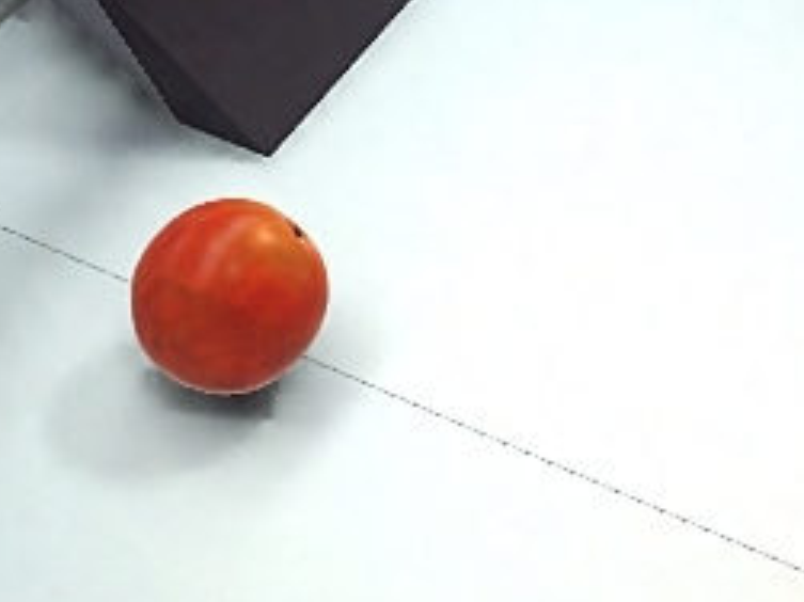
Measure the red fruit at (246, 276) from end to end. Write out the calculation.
True span ~ 7.6 cm
Edge pixels: (157, 366), (297, 226)
Apparent span = sqrt((297 - 157)**2 + (366 - 226)**2) = 198 px
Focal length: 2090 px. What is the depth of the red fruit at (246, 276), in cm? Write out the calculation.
Distance from the camera = focal length * true span / apparent span = 2090 * 7.6 / 198 = 80.2 cm
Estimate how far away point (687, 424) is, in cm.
84.0
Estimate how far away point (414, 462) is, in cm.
81.2
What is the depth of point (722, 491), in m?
0.82
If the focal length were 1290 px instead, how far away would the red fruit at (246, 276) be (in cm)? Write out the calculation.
Distance from the camera = focal length * true span / apparent span = 1290 * 7.6 / 198 = 49.5 cm
